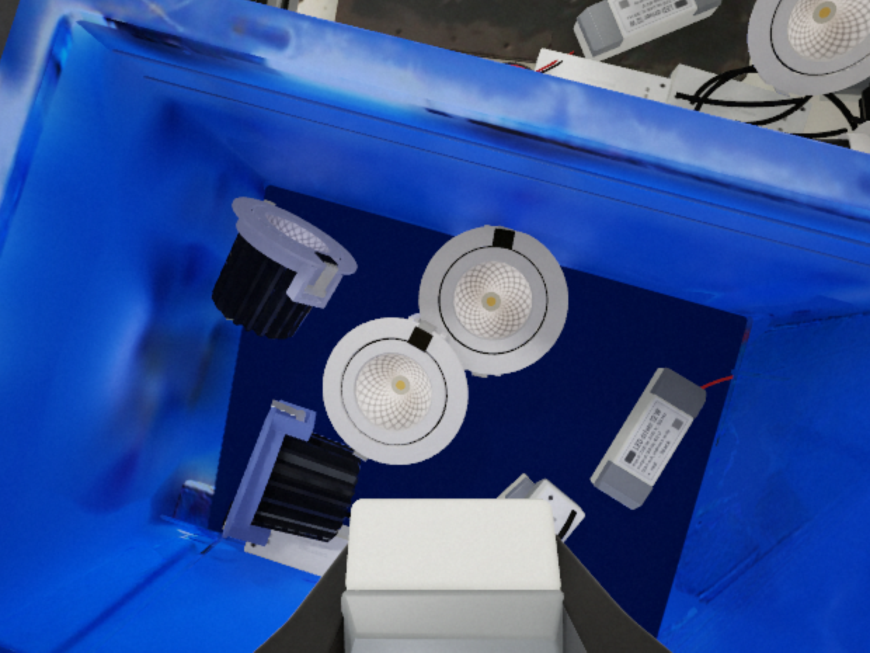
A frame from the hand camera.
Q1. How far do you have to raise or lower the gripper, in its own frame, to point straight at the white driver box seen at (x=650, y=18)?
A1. 0.122 metres up

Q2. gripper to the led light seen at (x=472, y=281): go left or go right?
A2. right

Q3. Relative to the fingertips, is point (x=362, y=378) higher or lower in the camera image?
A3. higher

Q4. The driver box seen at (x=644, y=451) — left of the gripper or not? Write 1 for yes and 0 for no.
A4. 0

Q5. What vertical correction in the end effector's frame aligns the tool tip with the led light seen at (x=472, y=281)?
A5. 0.029 metres down

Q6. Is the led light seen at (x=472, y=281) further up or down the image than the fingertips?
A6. up

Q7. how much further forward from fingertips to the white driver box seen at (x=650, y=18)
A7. 0.343 metres

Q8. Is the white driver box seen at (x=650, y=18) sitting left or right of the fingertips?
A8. right

